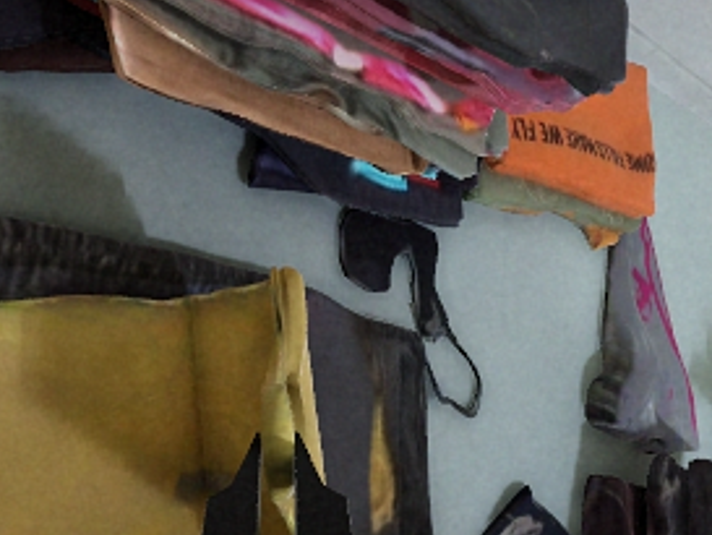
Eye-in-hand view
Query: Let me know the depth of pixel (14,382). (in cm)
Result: about 19.0 centimetres
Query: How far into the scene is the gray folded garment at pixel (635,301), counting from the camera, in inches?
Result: about 24.8 inches
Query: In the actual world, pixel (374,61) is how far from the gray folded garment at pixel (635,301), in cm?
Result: about 49.3 centimetres
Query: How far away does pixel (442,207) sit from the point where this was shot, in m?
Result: about 0.414 metres
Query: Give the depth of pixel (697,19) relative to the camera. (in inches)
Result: about 27.9 inches
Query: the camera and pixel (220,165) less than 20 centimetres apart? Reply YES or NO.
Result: NO
